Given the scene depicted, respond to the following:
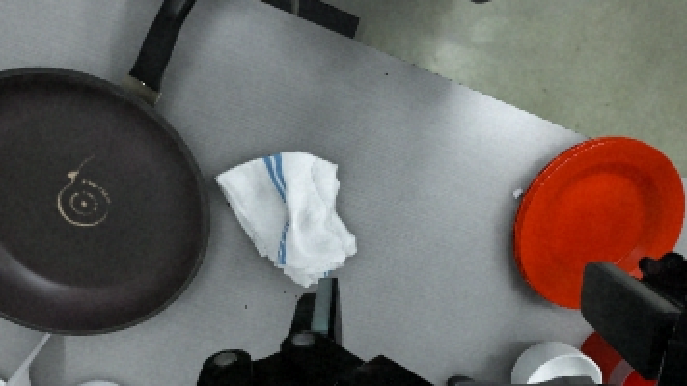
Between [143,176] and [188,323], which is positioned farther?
[188,323]

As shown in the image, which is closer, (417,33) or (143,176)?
(143,176)

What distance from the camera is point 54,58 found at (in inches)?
20.12

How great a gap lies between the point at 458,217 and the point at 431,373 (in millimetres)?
264

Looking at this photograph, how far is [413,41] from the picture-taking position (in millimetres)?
1479

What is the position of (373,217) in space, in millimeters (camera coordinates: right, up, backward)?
(42, -35, -613)

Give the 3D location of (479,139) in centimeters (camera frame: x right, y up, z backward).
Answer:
(18.7, 7.2, -61.0)

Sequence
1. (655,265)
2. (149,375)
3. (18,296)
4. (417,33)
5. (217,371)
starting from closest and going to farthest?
(217,371) → (655,265) → (18,296) → (149,375) → (417,33)

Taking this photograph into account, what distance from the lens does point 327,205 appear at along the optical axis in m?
0.55

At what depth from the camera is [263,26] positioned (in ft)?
1.76

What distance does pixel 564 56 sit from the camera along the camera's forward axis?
61.74 inches

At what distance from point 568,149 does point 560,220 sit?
0.346 ft

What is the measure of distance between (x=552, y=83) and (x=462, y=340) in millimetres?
1223

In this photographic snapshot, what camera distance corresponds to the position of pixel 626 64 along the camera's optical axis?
1.61 meters

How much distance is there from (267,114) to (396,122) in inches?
6.61

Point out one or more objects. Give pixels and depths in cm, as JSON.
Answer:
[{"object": "white blue striped towel", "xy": [307, 236], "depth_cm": 52.1}, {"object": "black frying pan", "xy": [0, 192], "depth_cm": 52.9}]

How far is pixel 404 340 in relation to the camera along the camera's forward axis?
2.189 ft

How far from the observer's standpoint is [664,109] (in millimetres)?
1674
